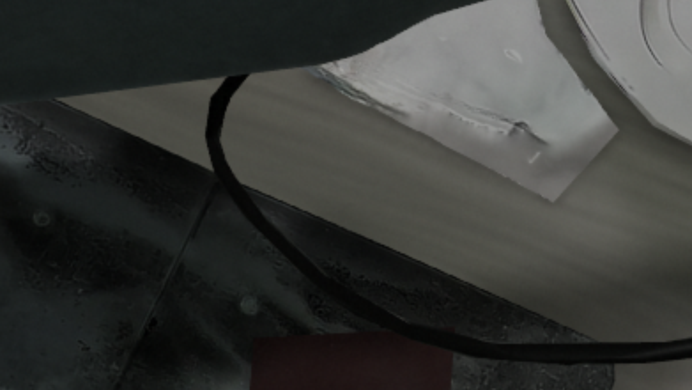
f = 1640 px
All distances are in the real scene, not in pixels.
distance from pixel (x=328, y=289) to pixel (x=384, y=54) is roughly 70.4 centimetres
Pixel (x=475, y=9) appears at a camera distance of 118.6 centimetres.
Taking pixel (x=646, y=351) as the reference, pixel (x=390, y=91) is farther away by 75.4 centimetres.
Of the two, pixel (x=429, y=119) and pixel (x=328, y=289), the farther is pixel (x=429, y=119).
